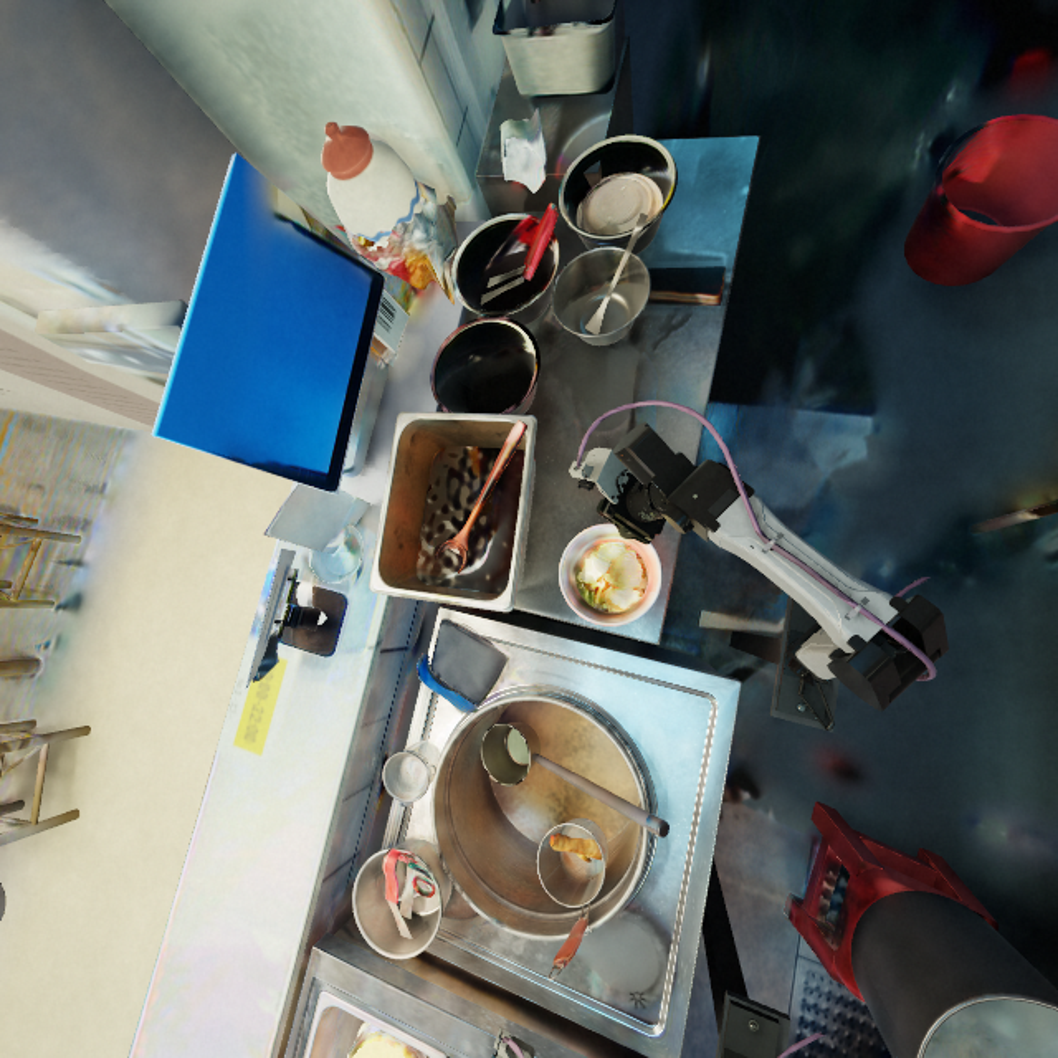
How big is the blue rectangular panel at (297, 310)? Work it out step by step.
Actual size: about 38.1 cm
Edges: (252, 467), (322, 224)
Size in pixels = sqrt((322 - 252)^2 + (467 - 224)^2) = 253 px
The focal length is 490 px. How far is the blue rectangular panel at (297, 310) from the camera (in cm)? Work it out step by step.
Depth = focal length * actual size / size in pixels = 490 * 38.1 / 253 = 73.8 cm
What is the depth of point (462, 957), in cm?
93.2
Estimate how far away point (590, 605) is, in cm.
83.9
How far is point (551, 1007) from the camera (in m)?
0.879
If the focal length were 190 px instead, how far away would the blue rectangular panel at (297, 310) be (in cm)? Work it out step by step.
Depth = focal length * actual size / size in pixels = 190 * 38.1 / 253 = 28.6 cm
